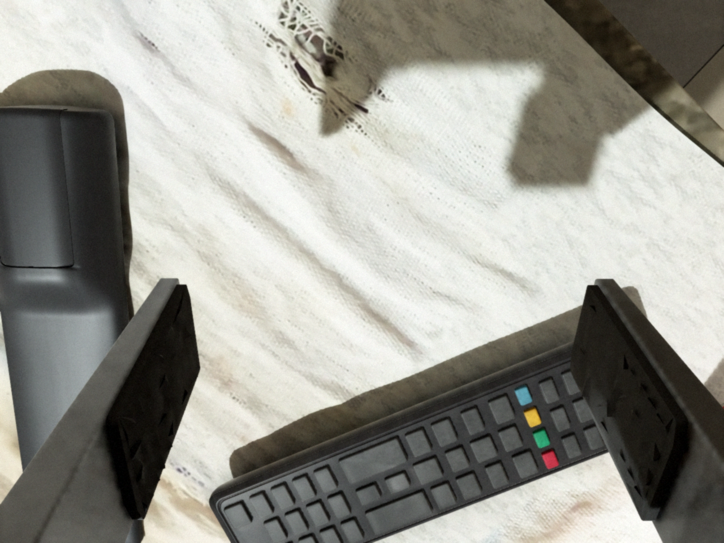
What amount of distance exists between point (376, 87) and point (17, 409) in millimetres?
180

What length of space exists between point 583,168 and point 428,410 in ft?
0.339

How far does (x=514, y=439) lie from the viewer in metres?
0.220

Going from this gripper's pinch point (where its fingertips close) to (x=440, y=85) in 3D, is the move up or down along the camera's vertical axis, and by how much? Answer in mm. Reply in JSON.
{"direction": "up", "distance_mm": 77}

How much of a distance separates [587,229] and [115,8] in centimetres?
18.3

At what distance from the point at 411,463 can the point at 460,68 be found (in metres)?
0.143

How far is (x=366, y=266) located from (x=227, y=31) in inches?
3.72

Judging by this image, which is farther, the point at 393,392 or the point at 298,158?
the point at 393,392

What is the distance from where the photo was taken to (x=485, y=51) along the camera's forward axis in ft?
0.685

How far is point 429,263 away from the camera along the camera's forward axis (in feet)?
0.743

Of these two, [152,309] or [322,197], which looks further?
[322,197]

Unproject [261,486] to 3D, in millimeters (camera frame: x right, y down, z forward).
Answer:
(-38, 80, 227)

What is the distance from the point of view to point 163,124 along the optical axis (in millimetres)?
216

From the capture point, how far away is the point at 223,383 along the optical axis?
23.8 cm

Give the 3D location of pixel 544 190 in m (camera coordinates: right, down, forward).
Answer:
(0.066, -0.029, 0.220)

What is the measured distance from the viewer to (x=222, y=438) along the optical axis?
0.798 ft

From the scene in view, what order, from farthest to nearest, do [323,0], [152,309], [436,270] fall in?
[436,270] → [323,0] → [152,309]

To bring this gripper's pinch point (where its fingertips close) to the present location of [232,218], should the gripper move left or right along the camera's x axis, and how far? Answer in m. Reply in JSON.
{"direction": "left", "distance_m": 0.053}

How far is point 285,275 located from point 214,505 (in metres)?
0.091

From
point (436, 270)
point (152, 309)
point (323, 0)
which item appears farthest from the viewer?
point (436, 270)

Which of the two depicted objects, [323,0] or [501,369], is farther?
[501,369]

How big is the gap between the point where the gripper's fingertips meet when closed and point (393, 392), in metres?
0.106

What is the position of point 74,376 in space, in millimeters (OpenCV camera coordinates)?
(-107, 39, 225)

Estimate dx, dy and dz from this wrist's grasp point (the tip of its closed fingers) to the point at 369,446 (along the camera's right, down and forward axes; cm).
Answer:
(-0.3, 5.1, 8.3)

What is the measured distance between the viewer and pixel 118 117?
0.216 meters

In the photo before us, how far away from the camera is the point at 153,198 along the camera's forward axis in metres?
0.222

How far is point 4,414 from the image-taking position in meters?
0.245
